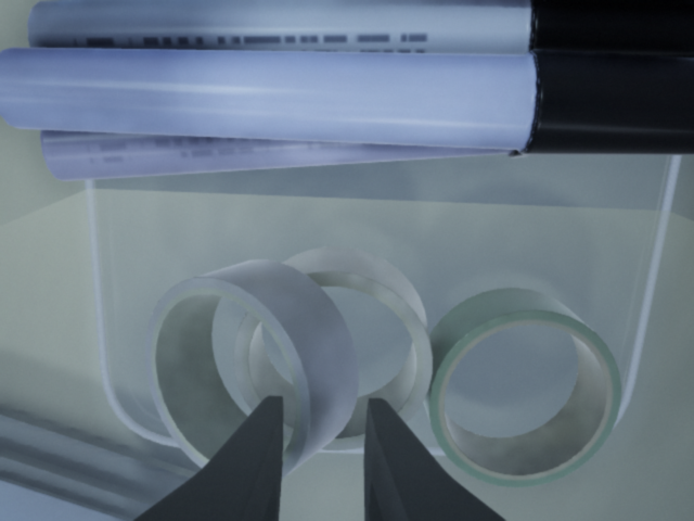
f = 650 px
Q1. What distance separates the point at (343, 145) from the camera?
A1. about 128mm

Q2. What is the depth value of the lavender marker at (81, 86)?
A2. about 111mm

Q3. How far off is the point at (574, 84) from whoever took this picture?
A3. about 108mm

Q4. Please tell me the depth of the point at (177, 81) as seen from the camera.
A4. about 110mm

